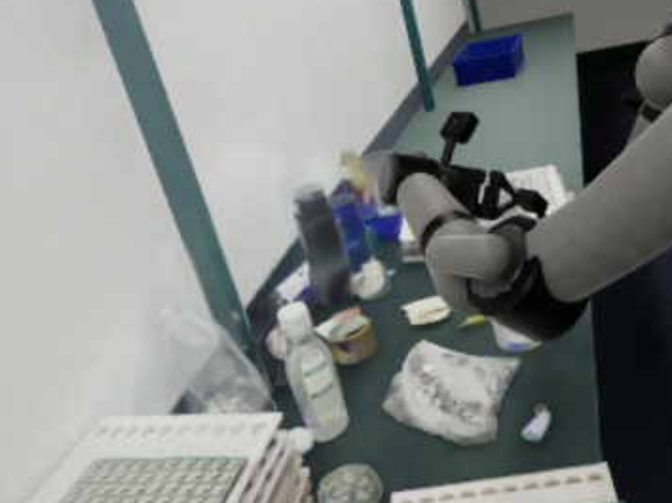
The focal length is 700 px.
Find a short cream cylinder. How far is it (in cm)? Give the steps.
Pixel: (369, 281)
Endpoints: (366, 262), (376, 297)
Apparent size = sqrt((376 - 366)^2 + (297 - 262)^2) = 36 px
True size ≈ 8.2 cm
Depth = focal length * true size / apparent size = 700 * 8.2 / 36 = 159.4 cm
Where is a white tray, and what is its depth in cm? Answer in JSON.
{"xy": [475, 486], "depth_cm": 91.3}
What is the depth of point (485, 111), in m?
2.67
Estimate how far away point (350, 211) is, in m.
1.53
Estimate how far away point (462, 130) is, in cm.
94.9
